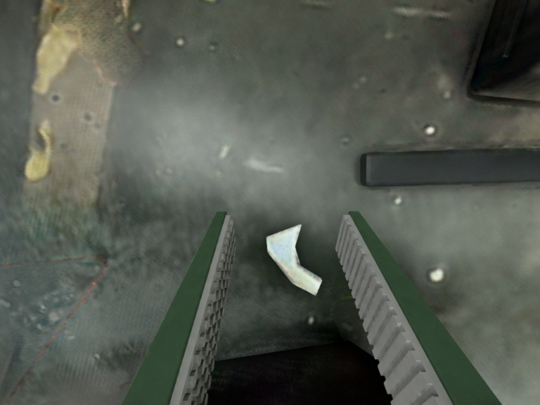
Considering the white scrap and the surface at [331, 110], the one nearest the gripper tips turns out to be the white scrap.
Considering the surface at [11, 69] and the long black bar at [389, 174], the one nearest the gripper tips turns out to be the long black bar.
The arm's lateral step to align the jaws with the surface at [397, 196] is 7.9 cm right.
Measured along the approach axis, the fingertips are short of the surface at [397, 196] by 4.3 cm.
